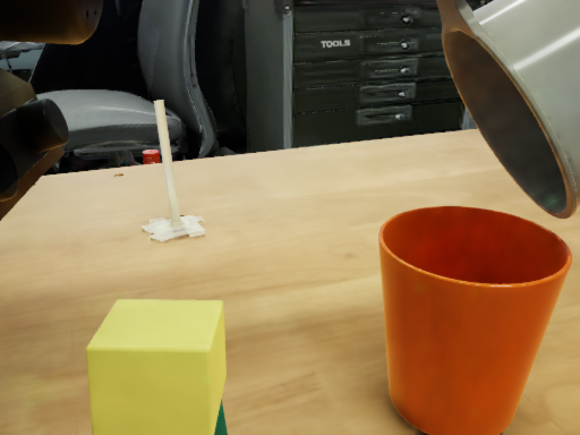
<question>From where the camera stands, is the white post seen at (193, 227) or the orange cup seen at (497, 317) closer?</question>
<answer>The orange cup</answer>
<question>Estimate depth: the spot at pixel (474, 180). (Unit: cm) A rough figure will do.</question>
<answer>Approx. 55 centimeters</answer>
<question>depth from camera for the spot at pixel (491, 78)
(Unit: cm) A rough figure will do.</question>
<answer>Approx. 25 centimeters</answer>
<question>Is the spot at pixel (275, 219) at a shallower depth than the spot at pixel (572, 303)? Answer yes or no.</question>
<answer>No</answer>
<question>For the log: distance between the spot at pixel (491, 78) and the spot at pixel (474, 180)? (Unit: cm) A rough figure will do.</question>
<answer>Approx. 32 centimeters</answer>
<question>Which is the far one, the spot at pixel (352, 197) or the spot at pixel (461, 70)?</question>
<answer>The spot at pixel (352, 197)</answer>
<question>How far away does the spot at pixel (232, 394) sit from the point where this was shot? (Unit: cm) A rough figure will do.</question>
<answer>Approx. 27 centimeters</answer>
